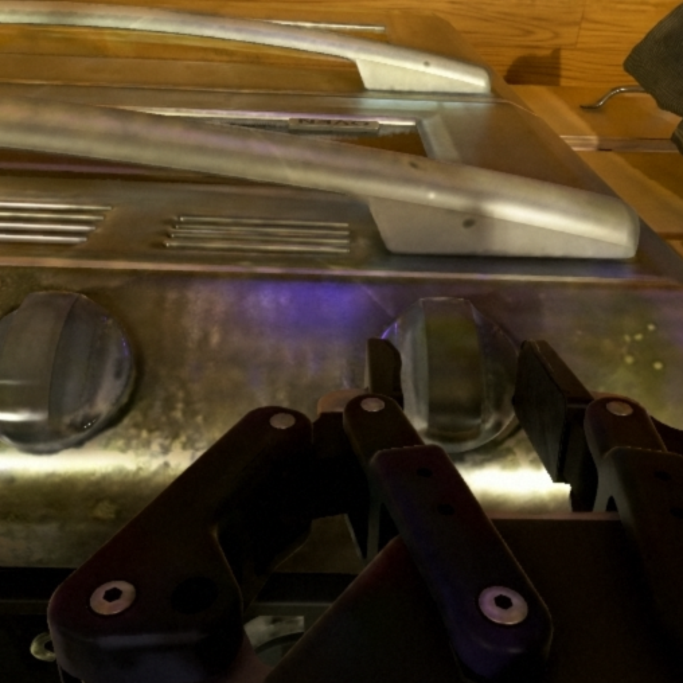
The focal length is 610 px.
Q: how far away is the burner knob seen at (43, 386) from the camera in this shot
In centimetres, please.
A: 17.4
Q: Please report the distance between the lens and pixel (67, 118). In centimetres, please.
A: 21.9
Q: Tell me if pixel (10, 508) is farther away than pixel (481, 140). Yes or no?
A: no
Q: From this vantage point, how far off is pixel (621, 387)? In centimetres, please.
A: 19.6
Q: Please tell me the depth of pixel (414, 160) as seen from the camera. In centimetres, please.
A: 23.2
